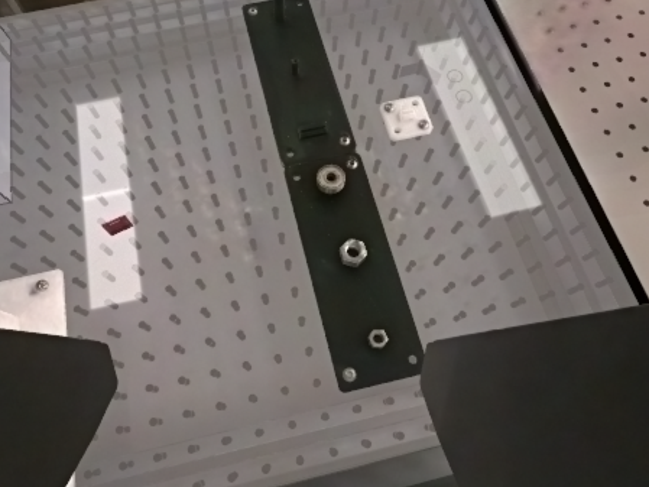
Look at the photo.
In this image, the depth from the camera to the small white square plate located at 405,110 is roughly 41.3cm.
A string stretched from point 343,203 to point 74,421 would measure 32.2cm.
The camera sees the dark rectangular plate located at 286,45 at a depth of 44.6cm.
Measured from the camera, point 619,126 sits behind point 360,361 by 10.5cm.
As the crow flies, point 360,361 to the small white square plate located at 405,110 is 23.0cm.
